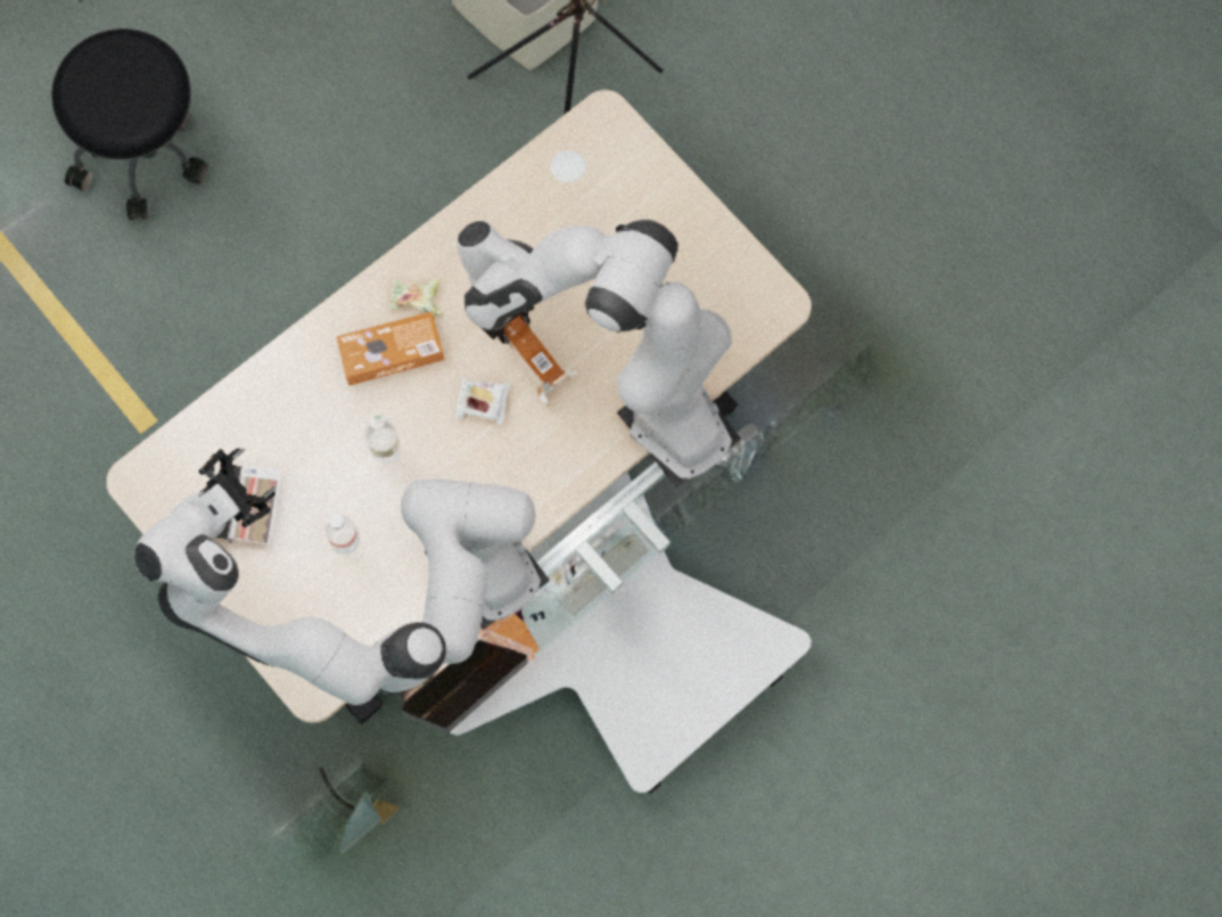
1. Tell me the distance between the camera and the clear water bottle located at (387, 452). Report lengths in feet.
14.5 ft
2. wondering how long the closed orange box located at (385, 354) is
Report lengths in feet.
0.7 ft
3. How far away does the small green snack bag located at (411, 295) sit from the point where this was shot? Report lengths in feet.
15.0 ft
